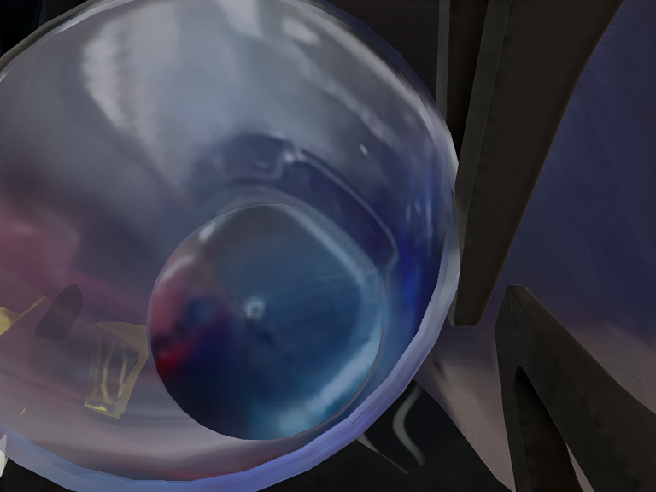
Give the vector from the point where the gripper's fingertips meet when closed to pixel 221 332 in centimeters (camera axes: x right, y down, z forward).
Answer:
(-1.7, 0.8, 1.8)

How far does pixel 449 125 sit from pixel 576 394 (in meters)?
0.041

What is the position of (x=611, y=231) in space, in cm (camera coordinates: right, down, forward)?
(9.9, -0.5, 22.1)

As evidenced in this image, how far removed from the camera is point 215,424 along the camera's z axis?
136mm

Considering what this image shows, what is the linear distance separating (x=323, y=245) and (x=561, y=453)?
0.066m

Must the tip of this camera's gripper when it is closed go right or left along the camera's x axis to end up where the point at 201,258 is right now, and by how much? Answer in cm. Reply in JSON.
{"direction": "left", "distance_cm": 2.3}

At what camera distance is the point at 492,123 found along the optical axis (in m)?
0.061

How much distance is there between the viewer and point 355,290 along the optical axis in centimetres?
14.2

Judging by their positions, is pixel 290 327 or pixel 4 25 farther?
pixel 4 25

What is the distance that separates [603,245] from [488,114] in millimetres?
180

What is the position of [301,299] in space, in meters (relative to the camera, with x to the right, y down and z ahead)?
(-0.006, 0.012, 0.143)

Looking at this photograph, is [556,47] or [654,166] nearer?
[556,47]

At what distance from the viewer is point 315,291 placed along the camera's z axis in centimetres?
14.3

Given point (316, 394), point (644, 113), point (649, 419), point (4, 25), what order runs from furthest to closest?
point (4, 25) → point (644, 113) → point (316, 394) → point (649, 419)

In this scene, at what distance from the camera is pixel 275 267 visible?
0.478ft

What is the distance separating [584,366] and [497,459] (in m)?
0.127

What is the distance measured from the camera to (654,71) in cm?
21.2

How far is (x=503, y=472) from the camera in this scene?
20.9 cm

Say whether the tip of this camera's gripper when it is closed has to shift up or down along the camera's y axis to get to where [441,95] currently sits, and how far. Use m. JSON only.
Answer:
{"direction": "up", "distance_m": 0.033}

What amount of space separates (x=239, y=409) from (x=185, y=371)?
0.59 inches

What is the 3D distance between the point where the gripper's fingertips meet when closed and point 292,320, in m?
0.018

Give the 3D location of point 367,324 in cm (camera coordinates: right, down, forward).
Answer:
(0.9, 1.7, 13.9)

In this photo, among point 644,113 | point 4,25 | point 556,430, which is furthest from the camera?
point 4,25

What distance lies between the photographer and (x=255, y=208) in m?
0.151

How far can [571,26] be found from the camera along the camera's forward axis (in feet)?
0.180

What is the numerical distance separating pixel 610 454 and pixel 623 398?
0.036ft

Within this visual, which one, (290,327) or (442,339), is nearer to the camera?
(290,327)
